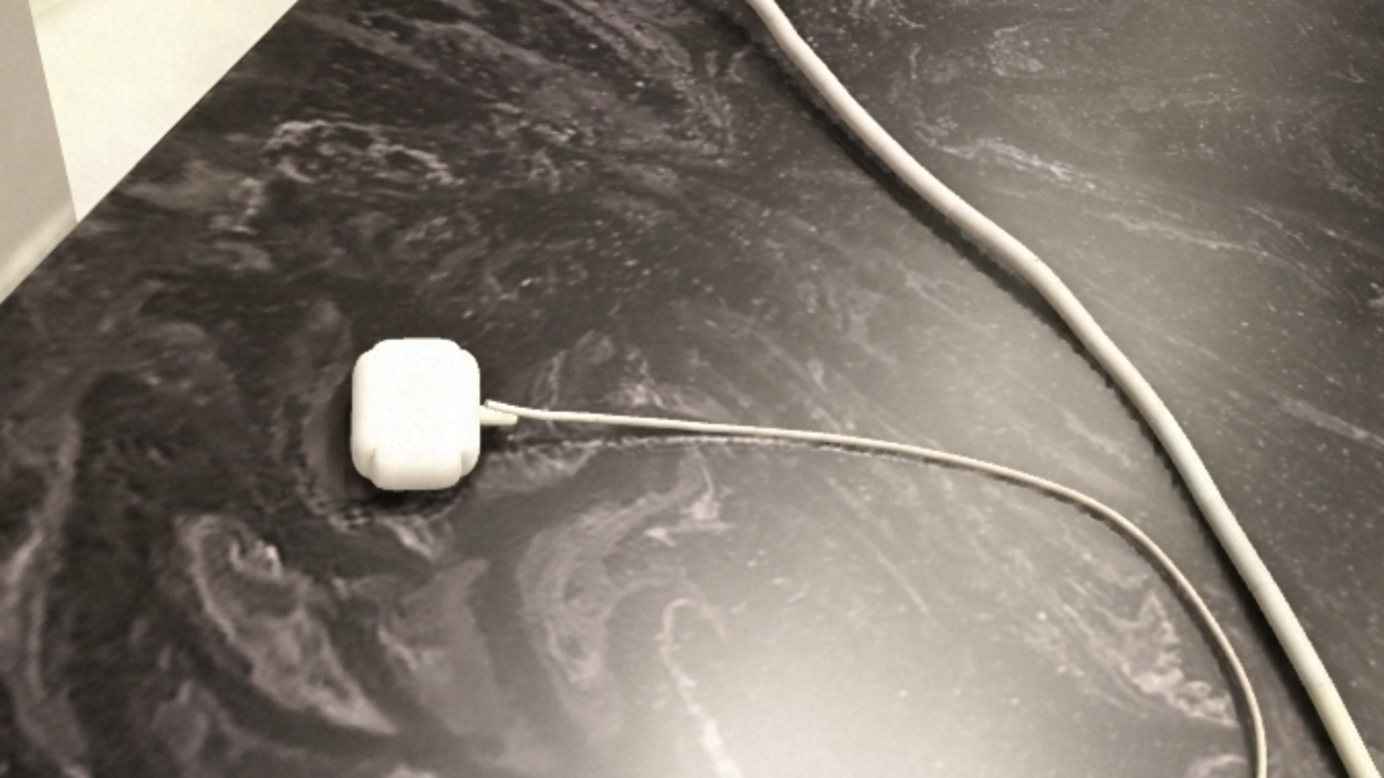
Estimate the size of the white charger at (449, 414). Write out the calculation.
Actual size ~ 5.5 cm
Edge pixels: (352, 414), (512, 414)
Size in the image = 512 - 352 = 160 px
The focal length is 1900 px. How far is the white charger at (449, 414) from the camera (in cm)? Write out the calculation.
Distance = focal length * actual size / size in the image = 1900 * 5.5 / 160 = 65.3 cm
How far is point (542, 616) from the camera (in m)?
0.619
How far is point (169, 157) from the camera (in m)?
0.733
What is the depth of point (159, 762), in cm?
57.5
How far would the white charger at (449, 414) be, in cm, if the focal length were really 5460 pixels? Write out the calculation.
Distance = focal length * actual size / size in the image = 5460 * 5.5 / 160 = 187.7 cm
